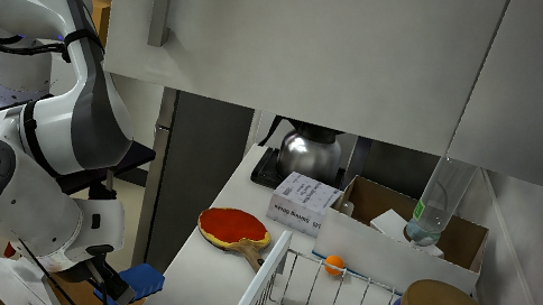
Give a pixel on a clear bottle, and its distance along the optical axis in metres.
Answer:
[451, 183], 1.067 metres

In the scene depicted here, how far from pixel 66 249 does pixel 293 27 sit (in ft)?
1.28

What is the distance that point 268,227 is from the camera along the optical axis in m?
1.28

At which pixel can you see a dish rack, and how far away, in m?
[257,286], 0.853 m

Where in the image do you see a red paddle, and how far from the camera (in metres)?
[248,238], 1.190 metres

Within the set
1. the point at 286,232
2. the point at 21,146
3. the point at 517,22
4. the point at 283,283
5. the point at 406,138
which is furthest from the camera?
the point at 283,283

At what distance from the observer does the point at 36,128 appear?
0.66m

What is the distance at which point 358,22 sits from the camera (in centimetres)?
51.3

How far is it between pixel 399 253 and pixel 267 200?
1.254 feet

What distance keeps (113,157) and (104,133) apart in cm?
3.6

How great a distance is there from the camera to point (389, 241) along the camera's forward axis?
113.0 centimetres

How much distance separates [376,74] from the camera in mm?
530

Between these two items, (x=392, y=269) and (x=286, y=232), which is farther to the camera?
(x=392, y=269)

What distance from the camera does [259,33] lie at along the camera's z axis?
52.2 cm

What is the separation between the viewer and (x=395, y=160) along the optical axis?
53.13 inches

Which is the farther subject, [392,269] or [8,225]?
[392,269]

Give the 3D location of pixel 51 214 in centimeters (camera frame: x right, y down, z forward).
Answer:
(-24.8, 7.0, 64.1)

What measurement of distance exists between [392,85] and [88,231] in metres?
0.41

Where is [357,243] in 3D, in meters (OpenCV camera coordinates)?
(0.176, 0.188, 1.165)

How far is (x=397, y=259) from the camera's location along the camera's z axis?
1135 millimetres
